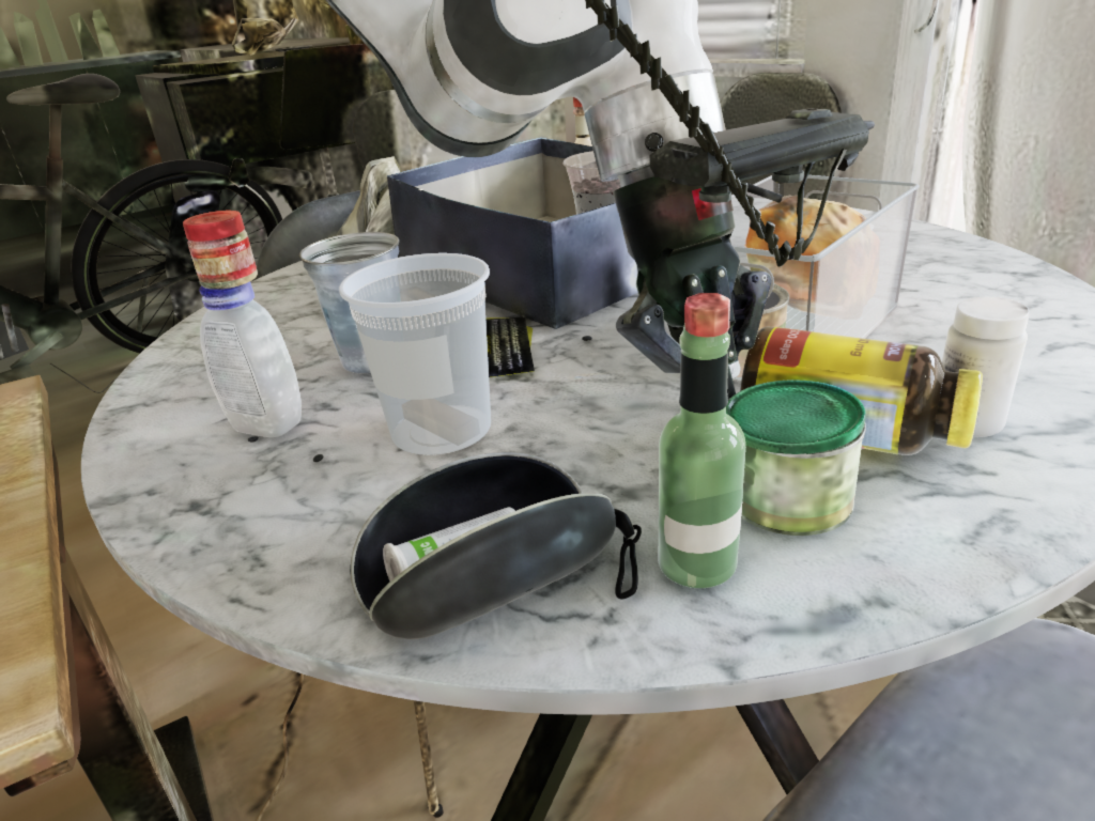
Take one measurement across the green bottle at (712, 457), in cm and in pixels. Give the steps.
Real size ≈ 4.8 cm
Edges: (658, 457), (745, 457)
Size in pixels = 745 − 658 = 87 px
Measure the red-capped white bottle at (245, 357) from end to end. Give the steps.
Real size ≈ 11.6 cm
Edges: (229, 309), (272, 437)
Size in pixels = √((272 − 229)² + (437 − 309)²) = 135 px
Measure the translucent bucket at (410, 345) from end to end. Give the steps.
Real size ≈ 16.6 cm
Edges: (414, 255), (415, 454)
Size in pixels = √((415 − 414)² + (454 − 255)²) = 199 px
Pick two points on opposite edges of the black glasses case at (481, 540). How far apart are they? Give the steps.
Real size ≈ 17.0 cm
Edges: (349, 566), (624, 512)
Size in pixels = √((624 − 349)² + (566 − 512)²) = 280 px
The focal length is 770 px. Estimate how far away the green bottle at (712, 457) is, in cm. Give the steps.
Depth = focal length × real size ÷ size in pixels = 770 × 4.8 ÷ 87 = 42.5 cm
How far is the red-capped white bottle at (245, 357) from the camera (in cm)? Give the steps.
Depth = focal length × real size ÷ size in pixels = 770 × 11.6 ÷ 135 = 66.2 cm
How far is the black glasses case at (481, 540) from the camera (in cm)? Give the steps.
Depth = focal length × real size ÷ size in pixels = 770 × 17.0 ÷ 280 = 46.8 cm
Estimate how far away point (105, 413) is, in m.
0.747
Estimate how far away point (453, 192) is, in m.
1.046
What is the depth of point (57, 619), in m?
0.548
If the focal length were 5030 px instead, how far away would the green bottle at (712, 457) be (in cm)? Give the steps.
Depth = focal length × real size ÷ size in pixels = 5030 × 4.8 ÷ 87 = 277.5 cm
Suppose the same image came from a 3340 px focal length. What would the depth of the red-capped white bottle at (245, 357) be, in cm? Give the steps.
Depth = focal length × real size ÷ size in pixels = 3340 × 11.6 ÷ 135 = 287.0 cm
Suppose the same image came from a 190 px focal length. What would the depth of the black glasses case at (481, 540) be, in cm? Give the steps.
Depth = focal length × real size ÷ size in pixels = 190 × 17.0 ÷ 280 = 11.5 cm
